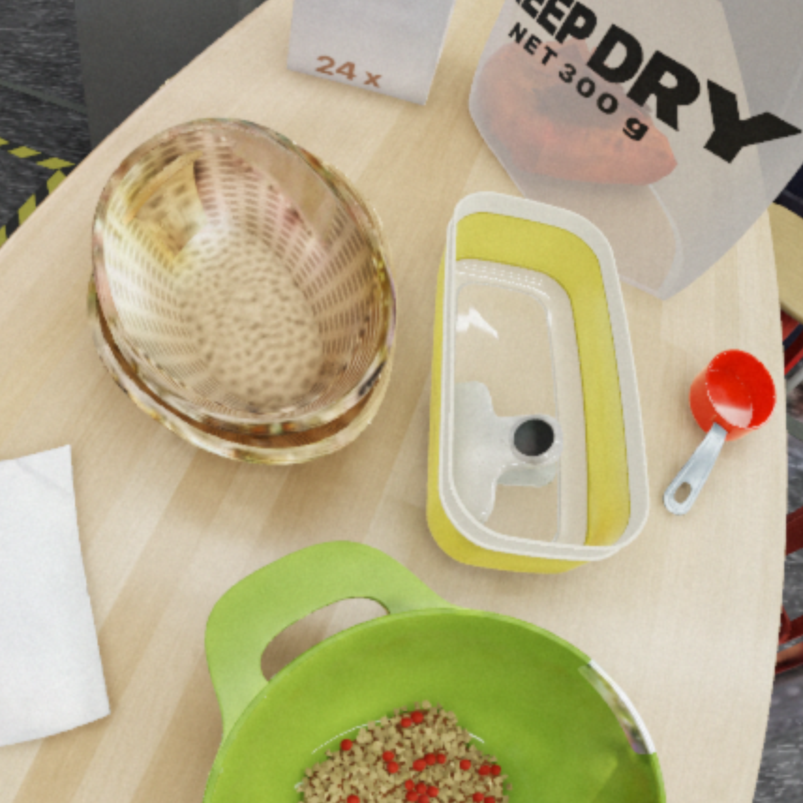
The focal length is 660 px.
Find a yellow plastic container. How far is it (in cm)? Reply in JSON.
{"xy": [526, 293], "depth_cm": 46.6}
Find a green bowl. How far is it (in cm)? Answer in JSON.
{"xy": [560, 713], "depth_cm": 26.9}
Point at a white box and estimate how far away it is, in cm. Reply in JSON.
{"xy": [385, 17], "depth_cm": 51.4}
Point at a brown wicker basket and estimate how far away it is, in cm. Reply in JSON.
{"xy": [304, 295], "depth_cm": 40.4}
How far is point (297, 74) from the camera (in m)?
0.580
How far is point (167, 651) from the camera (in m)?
0.301
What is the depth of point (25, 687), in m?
0.273
